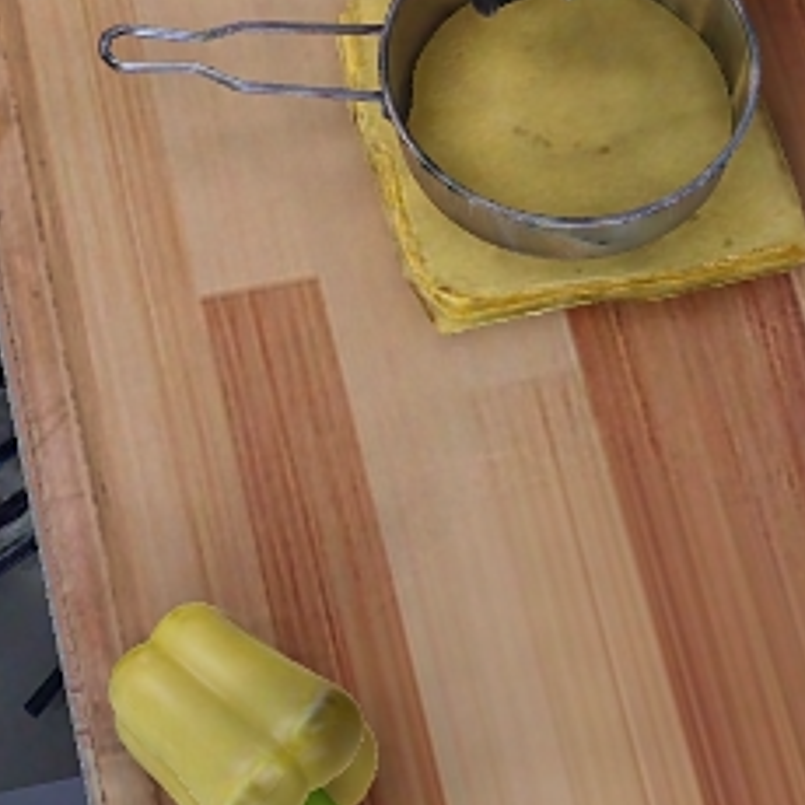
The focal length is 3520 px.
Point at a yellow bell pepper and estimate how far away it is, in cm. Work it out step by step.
Location: (299, 736)
Endpoints: (179, 803), (317, 675)
Size in pixels = sqrt((317 - 179)^2 + (803 - 675)^2) = 188 px
Physical size ≈ 4.6 cm
Depth = focal length * physical size / size in pixels = 3520 * 4.6 / 188 = 86.1 cm
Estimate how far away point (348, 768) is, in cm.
83.0
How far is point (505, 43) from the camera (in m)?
0.96
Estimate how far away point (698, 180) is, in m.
0.91
